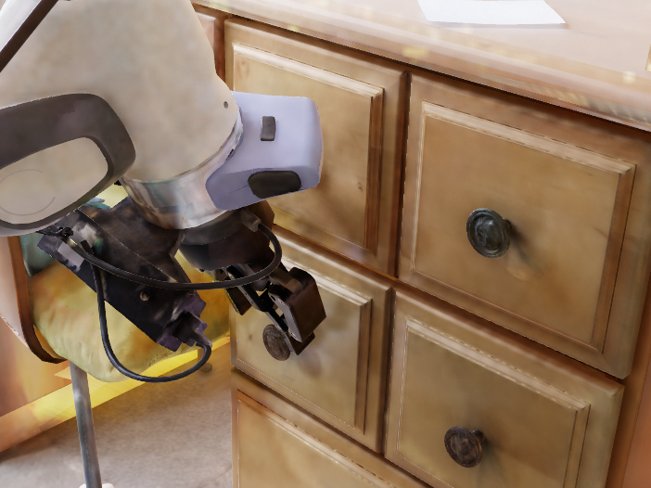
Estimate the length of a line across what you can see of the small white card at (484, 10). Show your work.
Actual size ≈ 8.5 cm
Opposite edges: (422, 10), (556, 12)
Apparent size = √((556 - 422)² + (12 - 10)²) = 134 px
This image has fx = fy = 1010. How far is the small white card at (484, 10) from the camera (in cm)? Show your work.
Depth = focal length × actual size / apparent size = 1010 × 8.5 / 134 = 64.1 cm
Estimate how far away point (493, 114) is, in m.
0.612
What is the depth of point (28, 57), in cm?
52.1
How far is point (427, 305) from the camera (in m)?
0.707
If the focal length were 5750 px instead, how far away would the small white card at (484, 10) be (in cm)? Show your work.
Depth = focal length × actual size / apparent size = 5750 × 8.5 / 134 = 364.7 cm
